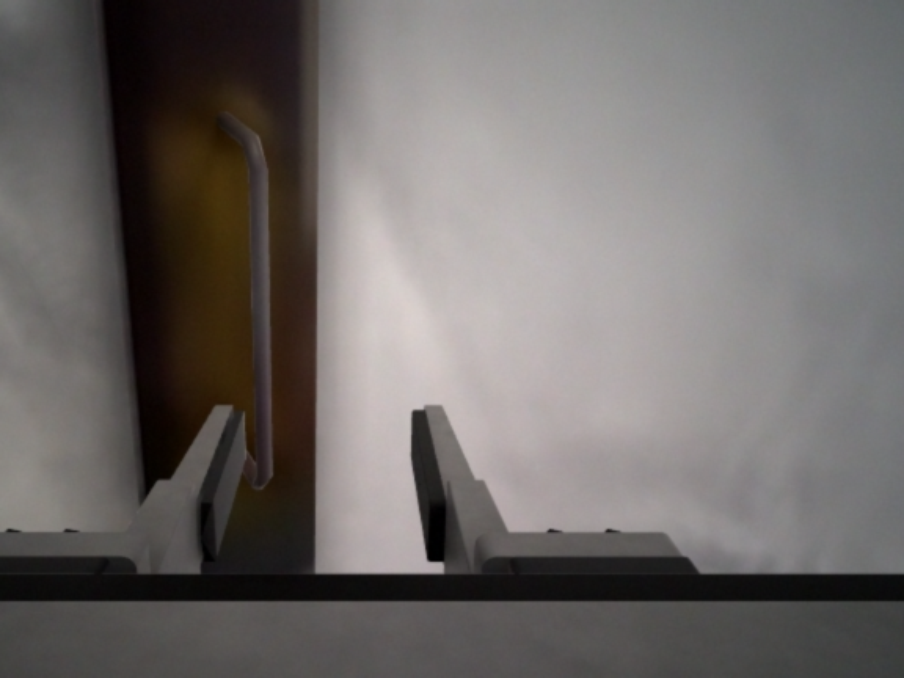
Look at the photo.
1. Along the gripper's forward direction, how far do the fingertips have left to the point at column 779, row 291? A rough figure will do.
18 cm.
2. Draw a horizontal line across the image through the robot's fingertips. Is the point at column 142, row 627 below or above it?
Below.
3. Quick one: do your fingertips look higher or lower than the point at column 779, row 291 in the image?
Lower.
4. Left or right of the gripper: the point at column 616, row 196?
Right.
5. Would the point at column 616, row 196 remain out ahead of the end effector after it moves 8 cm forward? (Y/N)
Y.
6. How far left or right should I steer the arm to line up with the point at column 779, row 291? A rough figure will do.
20 cm to the right.
